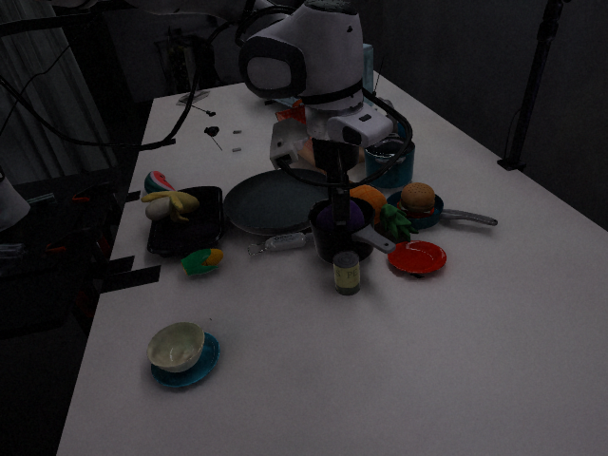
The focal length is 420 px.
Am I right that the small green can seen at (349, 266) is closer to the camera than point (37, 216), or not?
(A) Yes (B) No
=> A
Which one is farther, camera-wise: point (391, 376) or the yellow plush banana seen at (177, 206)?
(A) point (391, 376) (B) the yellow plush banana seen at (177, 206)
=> B
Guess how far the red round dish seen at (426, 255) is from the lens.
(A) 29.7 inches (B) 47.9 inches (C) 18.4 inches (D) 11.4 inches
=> A
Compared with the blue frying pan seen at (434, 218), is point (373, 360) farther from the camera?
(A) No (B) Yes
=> A
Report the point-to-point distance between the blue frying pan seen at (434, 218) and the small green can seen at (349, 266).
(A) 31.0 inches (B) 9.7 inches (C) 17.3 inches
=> B
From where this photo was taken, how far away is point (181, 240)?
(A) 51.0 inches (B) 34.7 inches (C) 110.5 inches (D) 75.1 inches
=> B
